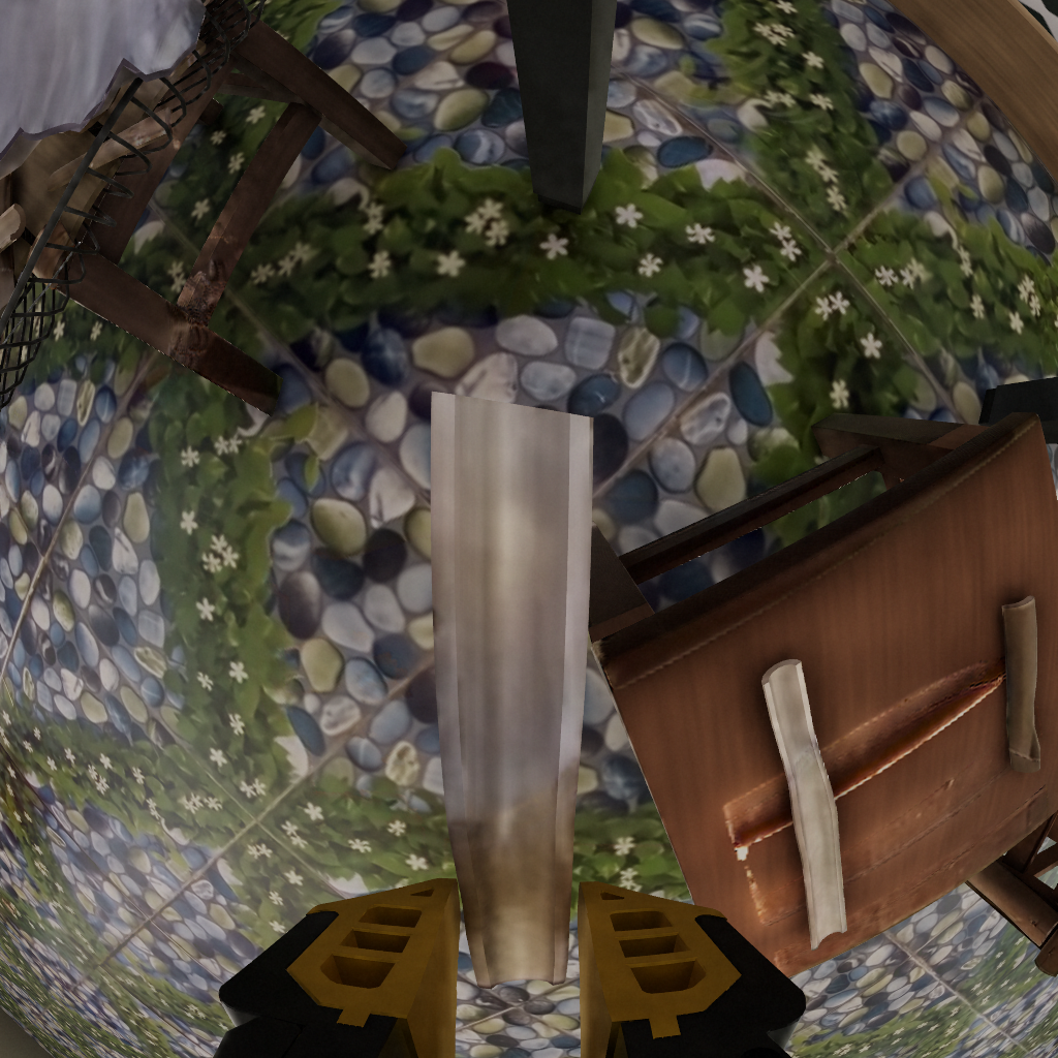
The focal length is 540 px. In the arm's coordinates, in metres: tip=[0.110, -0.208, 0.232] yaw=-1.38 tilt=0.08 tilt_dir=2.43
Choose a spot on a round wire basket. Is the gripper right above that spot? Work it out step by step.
Round wire basket: pixel (5, 315)
Going straight down, the gripper lands at: (552, 591)
Offset right in the picture ~ -0.166 m
Offset up in the picture ~ 0.155 m
Picture right, in the arm's axes = (cos(yaw), sin(yaw)) = (cos(-1.38), sin(-1.38)) = (0.190, -0.982)
Picture up, in the arm's axes = (-sin(yaw), cos(yaw)) = (0.982, 0.190)
Move = offset right * picture right + offset up * picture up = -0.166 * (0.190, -0.982) + 0.155 * (0.982, 0.190) = (0.121, 0.192) m
Target = tip + move = (0.110, -0.208) + (0.121, 0.192) = (0.231, -0.016) m
Length of the move = sqrt(0.121**2 + 0.192**2) = 0.227 m
Lined up (within 0.02 m)? 0.227 >= 0.02, so no
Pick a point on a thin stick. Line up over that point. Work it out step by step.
Thin stick: pixel (1019, 661)
Going straight down, the gripper lands at: (552, 591)
Offset right in the picture ~ 0.213 m
Offset up in the picture ~ 0.023 m (as if seen from straight overhead; perspective puts the point's pixel below the landing spot)
Picture right, in the arm's axes = (cos(yaw), sin(yaw)) = (cos(-1.38), sin(-1.38)) = (0.190, -0.982)
Picture up, in the arm's axes = (-sin(yaw), cos(yaw)) = (0.982, 0.190)
Move = offset right * picture right + offset up * picture up = 0.213 * (0.190, -0.982) + 0.023 * (0.982, 0.190) = (0.063, -0.205) m
Target = tip + move = (0.110, -0.208) + (0.063, -0.205) = (0.173, -0.413) m
Length of the move = sqrt(0.063**2 + (-0.205)**2) = 0.214 m
Already lined up (within 0.02 m)? 0.214 >= 0.02, so no
